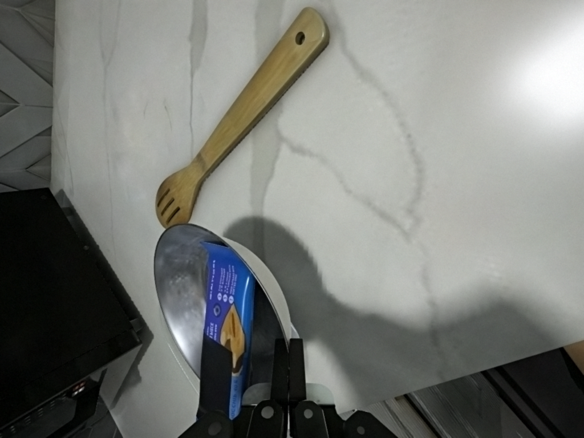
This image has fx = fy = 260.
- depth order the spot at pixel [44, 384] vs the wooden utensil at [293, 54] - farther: spot at pixel [44, 384]
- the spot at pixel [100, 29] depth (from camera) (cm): 32.6
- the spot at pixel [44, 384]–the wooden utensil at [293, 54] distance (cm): 49.4
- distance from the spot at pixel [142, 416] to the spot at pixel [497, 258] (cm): 80.3
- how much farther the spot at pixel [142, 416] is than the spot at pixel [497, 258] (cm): 47.1
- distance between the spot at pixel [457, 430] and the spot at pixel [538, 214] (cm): 82.4
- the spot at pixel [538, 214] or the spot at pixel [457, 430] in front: spot at pixel [538, 214]
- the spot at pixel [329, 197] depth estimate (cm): 20.2
